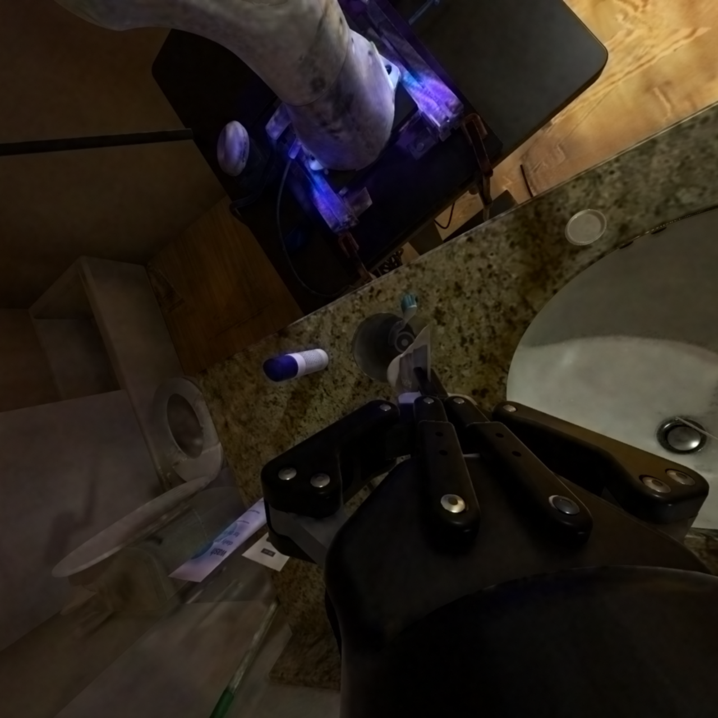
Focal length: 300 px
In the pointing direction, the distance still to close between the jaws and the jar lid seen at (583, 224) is 21.8 cm.
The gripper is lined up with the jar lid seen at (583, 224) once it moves 21.9 cm right and 9.6 cm up.
